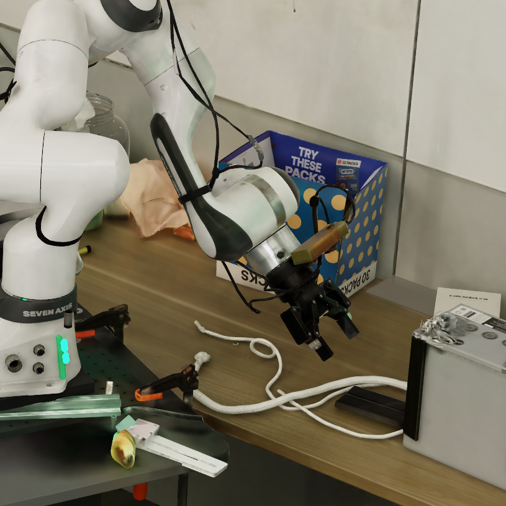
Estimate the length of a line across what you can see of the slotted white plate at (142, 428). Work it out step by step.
Real size ~ 16.2 cm
Edges: (128, 428), (227, 467)
Size in pixels = sqrt((227 - 128)**2 + (467 - 428)**2) = 106 px
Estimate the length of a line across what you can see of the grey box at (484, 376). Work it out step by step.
Real size ~ 25.7 cm
Edges: (475, 477), (491, 314)
Size in pixels = sqrt((491 - 475)**2 + (477 - 314)**2) = 164 px
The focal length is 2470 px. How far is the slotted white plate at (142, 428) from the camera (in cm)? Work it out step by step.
Distance from the camera = focal length * real size / size in pixels = 2470 * 16.2 / 106 = 377.5 cm
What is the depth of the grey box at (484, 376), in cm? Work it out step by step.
Distance from the camera = focal length * real size / size in pixels = 2470 * 25.7 / 164 = 387.1 cm
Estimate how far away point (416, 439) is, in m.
3.886
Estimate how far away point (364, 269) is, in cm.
441.2
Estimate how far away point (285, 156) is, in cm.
446.0
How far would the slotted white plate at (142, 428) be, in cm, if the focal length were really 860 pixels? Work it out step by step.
Distance from the camera = focal length * real size / size in pixels = 860 * 16.2 / 106 = 131.4 cm
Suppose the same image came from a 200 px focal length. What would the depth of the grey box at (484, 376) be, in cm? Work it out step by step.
Distance from the camera = focal length * real size / size in pixels = 200 * 25.7 / 164 = 31.3 cm
